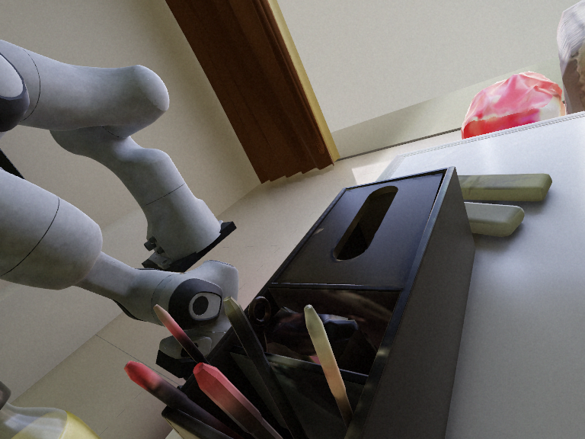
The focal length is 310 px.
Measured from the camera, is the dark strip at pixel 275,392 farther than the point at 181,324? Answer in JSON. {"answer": false}
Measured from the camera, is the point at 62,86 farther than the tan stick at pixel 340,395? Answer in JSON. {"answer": true}
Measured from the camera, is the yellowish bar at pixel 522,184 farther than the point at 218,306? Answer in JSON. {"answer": false}
